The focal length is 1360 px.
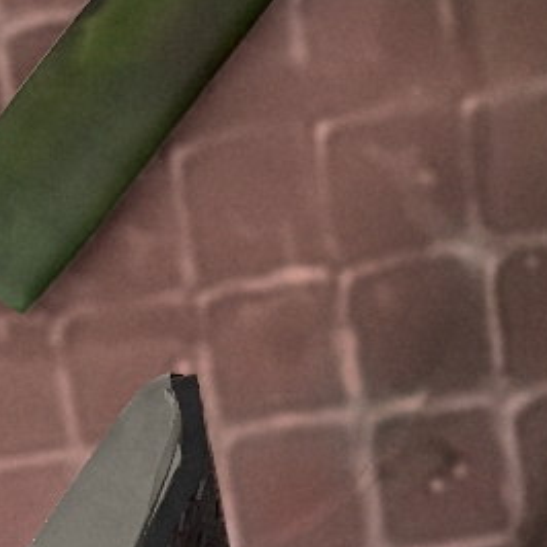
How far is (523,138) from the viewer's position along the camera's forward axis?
21.0 centimetres

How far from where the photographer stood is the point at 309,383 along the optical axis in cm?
21.6

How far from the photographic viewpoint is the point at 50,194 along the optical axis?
0.706ft

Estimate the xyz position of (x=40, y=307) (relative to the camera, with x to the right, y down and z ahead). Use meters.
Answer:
(-0.037, 0.006, 0.222)

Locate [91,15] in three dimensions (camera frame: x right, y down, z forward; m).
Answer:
(-0.027, -0.039, 0.215)

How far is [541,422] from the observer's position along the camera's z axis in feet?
0.692

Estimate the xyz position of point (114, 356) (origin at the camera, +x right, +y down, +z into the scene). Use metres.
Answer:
(-0.026, 0.014, 0.220)

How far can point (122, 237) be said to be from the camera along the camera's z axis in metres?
0.220

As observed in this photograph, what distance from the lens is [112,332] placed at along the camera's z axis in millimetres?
220

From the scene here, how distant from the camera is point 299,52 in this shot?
0.215 meters

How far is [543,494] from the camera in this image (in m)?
0.211

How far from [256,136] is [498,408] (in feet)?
0.187

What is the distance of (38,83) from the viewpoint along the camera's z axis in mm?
217
